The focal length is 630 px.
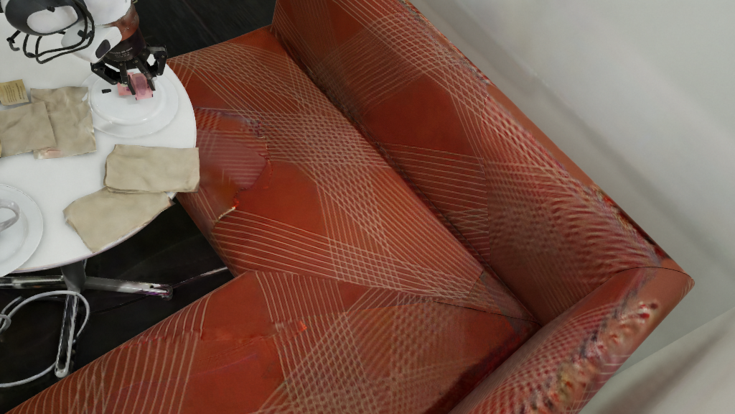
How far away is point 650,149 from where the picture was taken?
1.468 meters

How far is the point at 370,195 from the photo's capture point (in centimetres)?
161.9

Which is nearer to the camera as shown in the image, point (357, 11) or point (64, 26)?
point (64, 26)

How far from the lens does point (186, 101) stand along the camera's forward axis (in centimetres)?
129.9

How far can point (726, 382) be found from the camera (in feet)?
3.179

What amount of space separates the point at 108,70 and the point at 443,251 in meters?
0.869

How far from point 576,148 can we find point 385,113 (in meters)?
0.504

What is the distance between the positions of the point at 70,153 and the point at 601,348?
1.044 meters

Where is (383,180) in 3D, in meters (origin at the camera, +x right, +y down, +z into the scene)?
(0.043, -0.071, 1.659)

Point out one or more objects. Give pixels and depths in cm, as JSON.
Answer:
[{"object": "beige sugar packet", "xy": [11, 89], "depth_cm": 120.4}, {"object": "white cup", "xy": [7, 204], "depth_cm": 97.0}, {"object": "brown napkin", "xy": [73, 116], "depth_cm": 120.2}]

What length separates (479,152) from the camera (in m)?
1.480

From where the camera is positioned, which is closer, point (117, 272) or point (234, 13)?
point (117, 272)

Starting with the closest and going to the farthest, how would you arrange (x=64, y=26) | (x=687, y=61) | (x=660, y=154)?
(x=64, y=26) → (x=687, y=61) → (x=660, y=154)

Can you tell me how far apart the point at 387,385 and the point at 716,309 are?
827 mm

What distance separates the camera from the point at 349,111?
1.784 metres

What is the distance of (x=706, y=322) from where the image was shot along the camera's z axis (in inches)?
61.34

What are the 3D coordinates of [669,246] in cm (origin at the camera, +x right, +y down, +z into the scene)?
(74.1, 9.8, 154.5)

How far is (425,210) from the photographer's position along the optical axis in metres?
1.640
